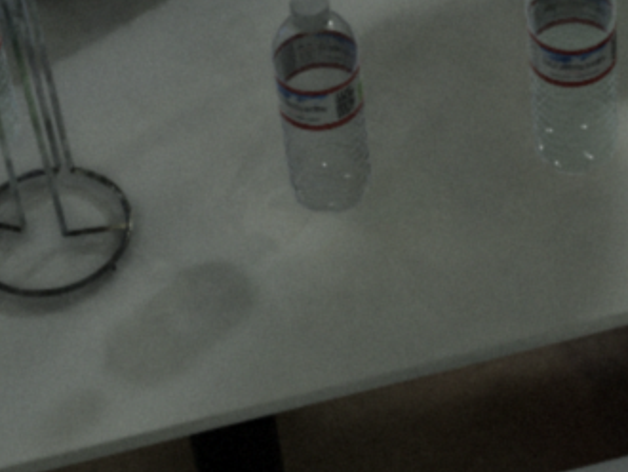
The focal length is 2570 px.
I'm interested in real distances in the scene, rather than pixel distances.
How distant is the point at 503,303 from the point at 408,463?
0.848m

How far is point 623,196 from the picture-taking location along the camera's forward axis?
188.3 cm

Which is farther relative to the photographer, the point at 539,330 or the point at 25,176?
the point at 25,176

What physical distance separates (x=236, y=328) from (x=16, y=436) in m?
0.174

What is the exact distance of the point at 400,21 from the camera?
202.0 centimetres

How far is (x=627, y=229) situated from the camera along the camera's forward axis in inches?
73.34

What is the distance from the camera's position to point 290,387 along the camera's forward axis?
179.6 centimetres

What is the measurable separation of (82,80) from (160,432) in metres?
0.347

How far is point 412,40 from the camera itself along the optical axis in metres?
2.005

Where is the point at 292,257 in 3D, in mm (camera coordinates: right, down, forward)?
(-16, 16, 1873)

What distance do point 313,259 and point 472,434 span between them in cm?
84.0

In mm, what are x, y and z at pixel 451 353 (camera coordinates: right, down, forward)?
(97, 82, 1804)

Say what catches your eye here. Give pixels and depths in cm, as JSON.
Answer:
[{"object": "grey metal wire holder", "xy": [8, 14], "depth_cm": 171.8}]

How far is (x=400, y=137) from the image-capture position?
6.364 feet

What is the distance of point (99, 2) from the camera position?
2.062 metres

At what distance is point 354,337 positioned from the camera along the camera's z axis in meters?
1.820
